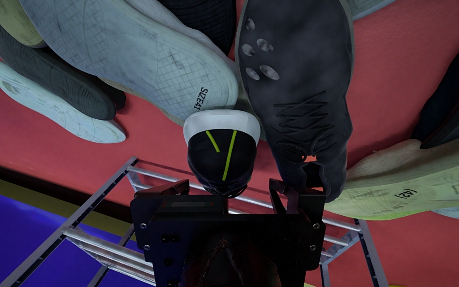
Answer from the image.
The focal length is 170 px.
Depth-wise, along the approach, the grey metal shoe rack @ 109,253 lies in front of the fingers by 8 cm.
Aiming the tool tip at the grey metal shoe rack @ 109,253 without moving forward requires 24 cm left and 20 cm down.
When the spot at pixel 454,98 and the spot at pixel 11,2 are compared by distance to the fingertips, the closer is the spot at pixel 454,98.
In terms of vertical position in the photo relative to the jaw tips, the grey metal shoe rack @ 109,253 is further down.
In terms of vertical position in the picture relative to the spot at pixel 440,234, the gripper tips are further up.
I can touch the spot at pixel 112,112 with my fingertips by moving 22 cm left, 7 cm up and 14 cm forward.
